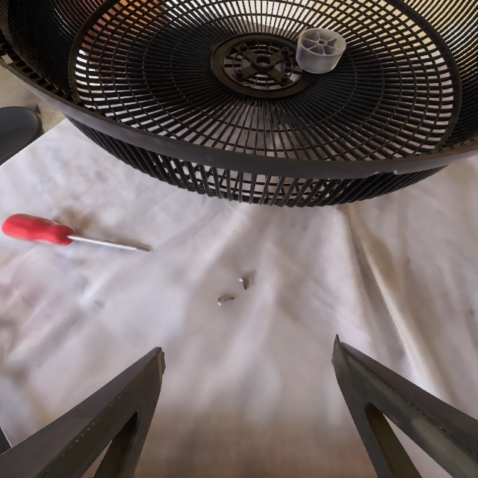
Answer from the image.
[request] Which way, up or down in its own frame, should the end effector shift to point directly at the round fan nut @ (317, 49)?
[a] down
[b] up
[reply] [b] up
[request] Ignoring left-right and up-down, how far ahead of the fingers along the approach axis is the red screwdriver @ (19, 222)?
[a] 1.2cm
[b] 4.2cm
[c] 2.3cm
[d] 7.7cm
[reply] [d] 7.7cm
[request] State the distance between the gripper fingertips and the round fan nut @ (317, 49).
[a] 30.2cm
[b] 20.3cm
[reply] [a] 30.2cm
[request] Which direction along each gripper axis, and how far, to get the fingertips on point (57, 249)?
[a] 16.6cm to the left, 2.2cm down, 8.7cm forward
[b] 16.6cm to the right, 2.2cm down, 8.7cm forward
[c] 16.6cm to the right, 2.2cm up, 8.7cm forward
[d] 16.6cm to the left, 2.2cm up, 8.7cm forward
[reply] [d] 16.6cm to the left, 2.2cm up, 8.7cm forward
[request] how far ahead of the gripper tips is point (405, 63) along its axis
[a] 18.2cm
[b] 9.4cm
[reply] [a] 18.2cm
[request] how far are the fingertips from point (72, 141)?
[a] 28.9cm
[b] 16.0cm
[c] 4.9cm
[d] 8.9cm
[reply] [a] 28.9cm
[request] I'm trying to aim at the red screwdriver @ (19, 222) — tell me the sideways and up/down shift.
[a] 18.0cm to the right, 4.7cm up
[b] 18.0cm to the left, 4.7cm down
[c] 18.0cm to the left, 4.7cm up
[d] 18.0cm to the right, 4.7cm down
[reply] [c] 18.0cm to the left, 4.7cm up
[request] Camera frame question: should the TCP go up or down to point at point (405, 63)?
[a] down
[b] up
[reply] [b] up
